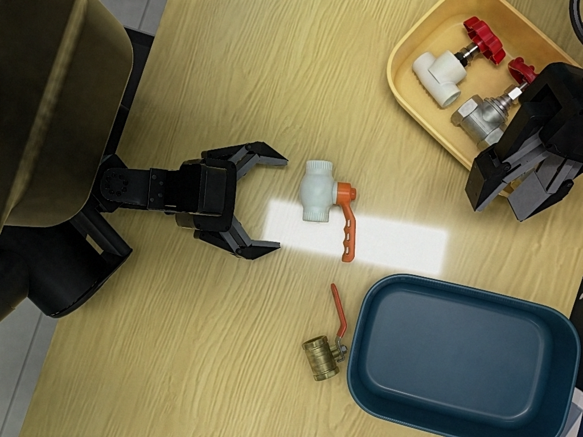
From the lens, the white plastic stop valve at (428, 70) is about 74.6 cm away.
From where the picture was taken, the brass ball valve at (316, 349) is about 74.5 cm away.
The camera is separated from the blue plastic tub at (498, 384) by 75.1 cm.
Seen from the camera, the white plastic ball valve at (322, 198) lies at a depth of 74.3 cm.
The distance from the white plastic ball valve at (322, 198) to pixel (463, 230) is 17.9 cm.
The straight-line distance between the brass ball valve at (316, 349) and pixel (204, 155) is 26.3 cm.
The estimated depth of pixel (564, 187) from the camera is 53.8 cm.
